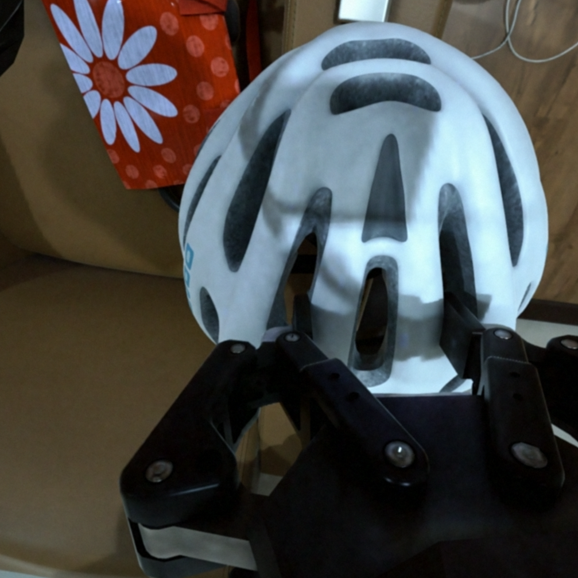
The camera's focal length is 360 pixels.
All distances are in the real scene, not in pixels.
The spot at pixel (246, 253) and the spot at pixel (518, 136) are 0.120 metres apart.
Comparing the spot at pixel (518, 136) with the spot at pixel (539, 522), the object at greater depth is the spot at pixel (518, 136).
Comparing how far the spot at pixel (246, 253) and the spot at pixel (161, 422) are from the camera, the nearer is the spot at pixel (161, 422).
